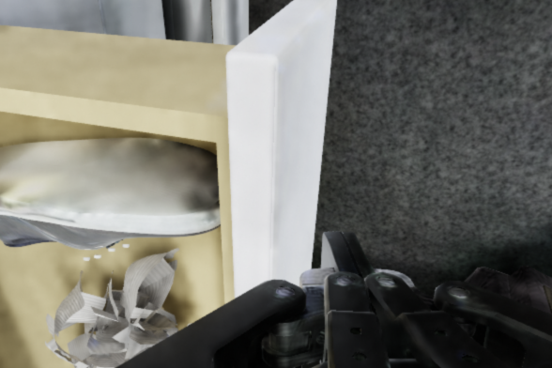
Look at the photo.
- up-down alignment to point <27, 121>, tool frame: 2cm up.
- three-part fingertip move to point <264, 167>: 3cm left; 3cm up; 1cm forward.
- point <27, 121> side relative to gripper (left/right): Left.
